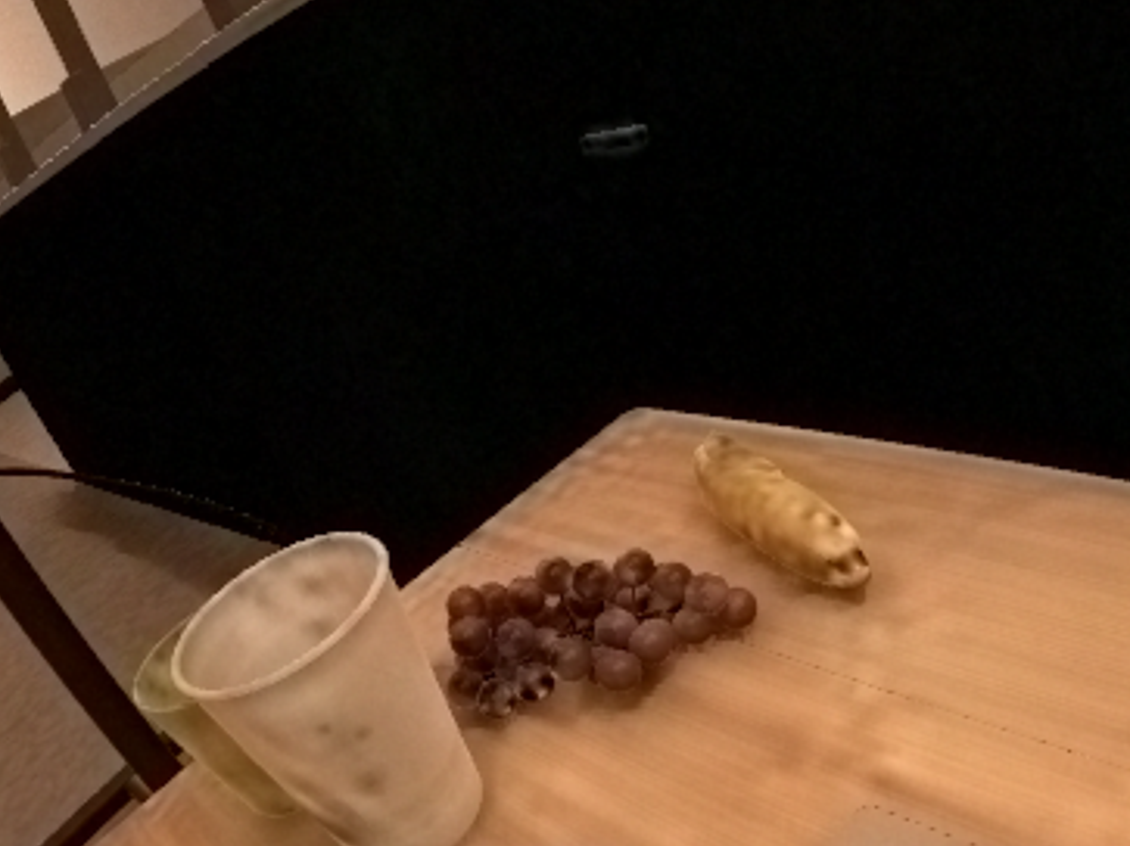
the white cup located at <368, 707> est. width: 7.1 centimetres
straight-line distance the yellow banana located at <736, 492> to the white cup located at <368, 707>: 19.9 centimetres
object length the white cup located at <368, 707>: 12.7 centimetres
